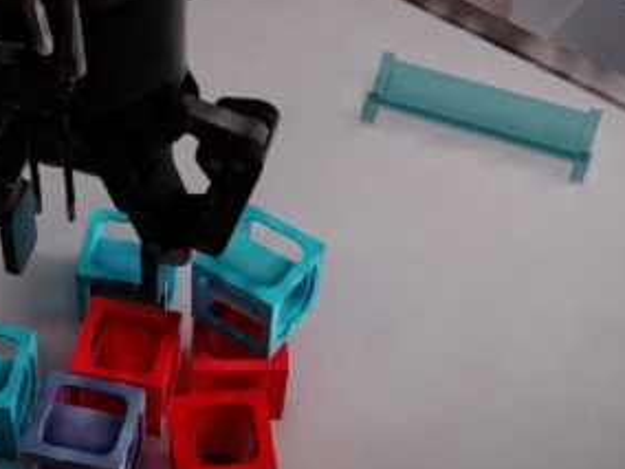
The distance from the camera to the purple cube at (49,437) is 0.553 meters.
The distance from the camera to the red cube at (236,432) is 0.577 meters.
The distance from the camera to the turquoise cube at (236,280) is 0.554 meters.
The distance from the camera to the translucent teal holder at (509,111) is 0.761 meters.
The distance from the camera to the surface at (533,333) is 0.666 meters.
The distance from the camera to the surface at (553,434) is 0.625 meters.
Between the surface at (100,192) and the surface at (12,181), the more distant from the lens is the surface at (100,192).
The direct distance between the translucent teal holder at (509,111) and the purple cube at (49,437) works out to 0.356 meters.
